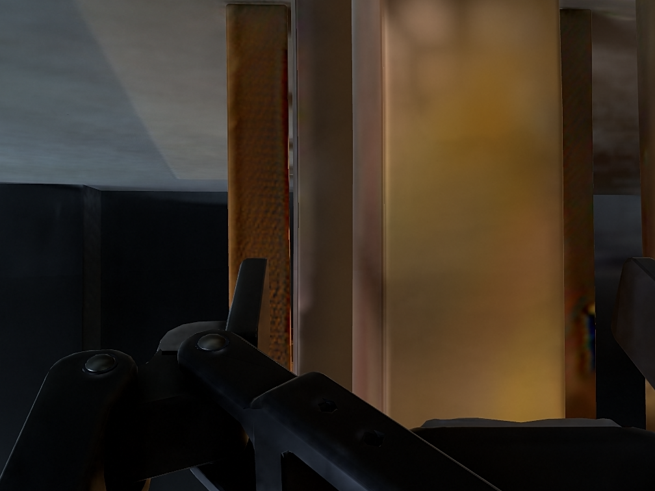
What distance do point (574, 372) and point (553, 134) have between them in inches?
16.60

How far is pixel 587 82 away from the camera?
0.530 metres

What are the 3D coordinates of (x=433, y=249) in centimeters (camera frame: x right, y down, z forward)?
(2.3, 0.1, 14.4)

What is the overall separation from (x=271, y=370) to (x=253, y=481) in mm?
23

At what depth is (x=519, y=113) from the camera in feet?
0.481

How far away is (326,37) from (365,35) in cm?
24.8

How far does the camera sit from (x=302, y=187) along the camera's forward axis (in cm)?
39.3

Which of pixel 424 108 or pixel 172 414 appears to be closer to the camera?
pixel 172 414

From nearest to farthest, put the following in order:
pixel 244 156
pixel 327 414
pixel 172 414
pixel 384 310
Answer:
pixel 327 414, pixel 172 414, pixel 384 310, pixel 244 156

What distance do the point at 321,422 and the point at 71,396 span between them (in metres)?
0.040

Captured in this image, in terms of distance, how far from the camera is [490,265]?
14.5 cm

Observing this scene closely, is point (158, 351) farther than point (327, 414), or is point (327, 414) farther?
point (158, 351)

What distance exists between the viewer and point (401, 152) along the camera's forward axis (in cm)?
14.3

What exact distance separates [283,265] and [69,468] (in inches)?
16.72

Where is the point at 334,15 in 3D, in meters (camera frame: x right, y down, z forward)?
(0.005, -0.142, 0.400)

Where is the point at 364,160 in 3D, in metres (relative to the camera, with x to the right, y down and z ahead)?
(0.009, -0.022, 0.164)

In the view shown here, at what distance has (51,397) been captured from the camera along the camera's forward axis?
0.099 meters

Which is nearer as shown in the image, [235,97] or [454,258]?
[454,258]

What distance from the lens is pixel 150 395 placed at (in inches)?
4.28

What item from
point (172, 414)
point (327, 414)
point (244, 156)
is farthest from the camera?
point (244, 156)

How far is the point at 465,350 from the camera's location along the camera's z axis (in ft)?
0.472

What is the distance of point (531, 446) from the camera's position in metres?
0.093
